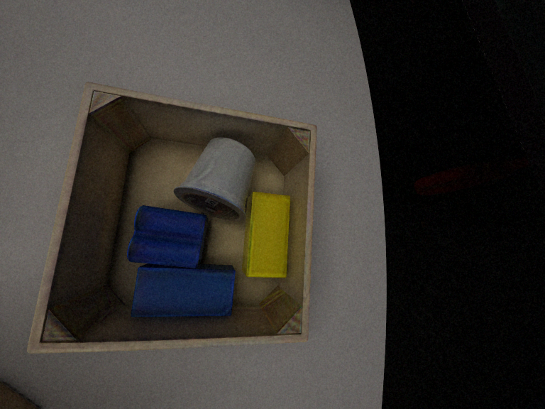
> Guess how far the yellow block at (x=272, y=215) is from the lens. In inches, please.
Roughly 6.3 in.
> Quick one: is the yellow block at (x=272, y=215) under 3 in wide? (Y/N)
Y.
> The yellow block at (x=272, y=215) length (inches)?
Roughly 2.3 in.
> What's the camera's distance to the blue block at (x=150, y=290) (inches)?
Roughly 5.4 in.
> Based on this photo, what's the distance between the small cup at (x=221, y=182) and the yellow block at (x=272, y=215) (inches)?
Roughly 1.7 in.
